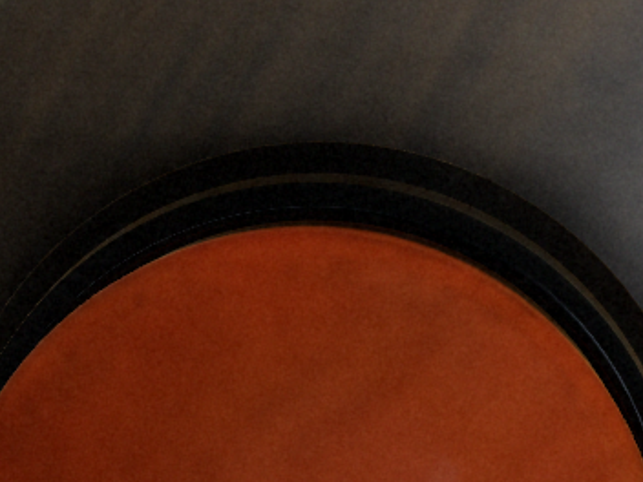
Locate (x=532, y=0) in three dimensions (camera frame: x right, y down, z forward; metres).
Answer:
(0.025, -0.029, 0.156)

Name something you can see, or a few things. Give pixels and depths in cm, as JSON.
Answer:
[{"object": "orange button", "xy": [194, 435], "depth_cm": 12.1}]

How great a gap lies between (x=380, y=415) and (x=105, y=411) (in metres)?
0.03

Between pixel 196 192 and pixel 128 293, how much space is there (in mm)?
23

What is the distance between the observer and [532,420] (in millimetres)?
122

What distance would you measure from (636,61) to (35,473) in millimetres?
83

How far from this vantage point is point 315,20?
15.9 cm

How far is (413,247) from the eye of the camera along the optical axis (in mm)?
128

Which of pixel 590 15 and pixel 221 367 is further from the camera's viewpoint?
pixel 590 15

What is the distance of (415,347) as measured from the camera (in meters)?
0.12

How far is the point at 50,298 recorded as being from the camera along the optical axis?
0.14 m

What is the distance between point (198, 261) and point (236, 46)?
42 mm

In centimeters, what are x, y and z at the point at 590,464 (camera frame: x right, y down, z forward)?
(2.5, 2.1, 12.3)

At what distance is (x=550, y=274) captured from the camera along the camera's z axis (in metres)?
0.14

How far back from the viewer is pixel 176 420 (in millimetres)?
122

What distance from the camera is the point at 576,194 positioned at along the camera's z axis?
0.16m
